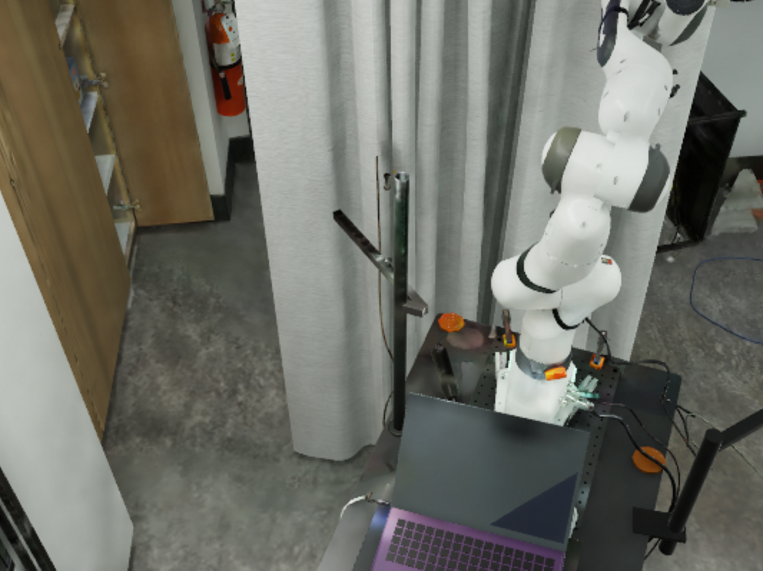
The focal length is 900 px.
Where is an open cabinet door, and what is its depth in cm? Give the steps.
Position in the image: (122, 29)
Opposite edges: (107, 116), (191, 100)
Size in the image = sqrt((191 - 107)^2 + (116 - 100)^2) = 86 px
True size ≈ 32.6 cm
Distance = focal length * true size / size in the image = 900 * 32.6 / 86 = 341.2 cm
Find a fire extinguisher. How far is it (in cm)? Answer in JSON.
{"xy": [228, 33], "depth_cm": 345.1}
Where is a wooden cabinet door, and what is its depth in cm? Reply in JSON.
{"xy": [35, 156], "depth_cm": 251.5}
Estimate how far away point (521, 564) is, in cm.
168.2
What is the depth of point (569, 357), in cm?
195.0
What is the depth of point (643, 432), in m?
2.035
